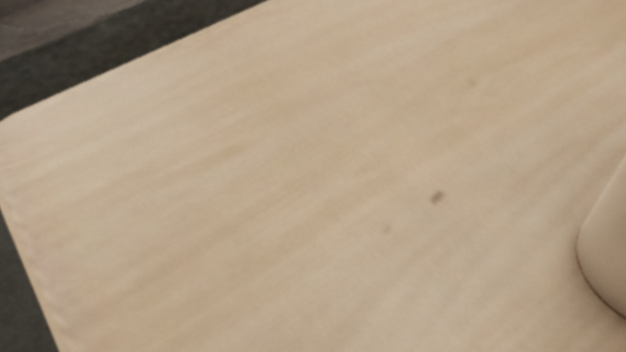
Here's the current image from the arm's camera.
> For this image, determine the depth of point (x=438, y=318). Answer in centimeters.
23.0 centimetres
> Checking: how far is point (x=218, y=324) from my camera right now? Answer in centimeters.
23.0 centimetres
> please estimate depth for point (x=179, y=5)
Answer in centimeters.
146.5 centimetres
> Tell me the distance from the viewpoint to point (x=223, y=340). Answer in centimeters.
22.5 centimetres
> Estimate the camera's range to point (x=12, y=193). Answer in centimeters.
27.7 centimetres
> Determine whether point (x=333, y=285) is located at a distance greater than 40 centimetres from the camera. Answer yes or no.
no
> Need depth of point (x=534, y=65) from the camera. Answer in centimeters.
33.1 centimetres
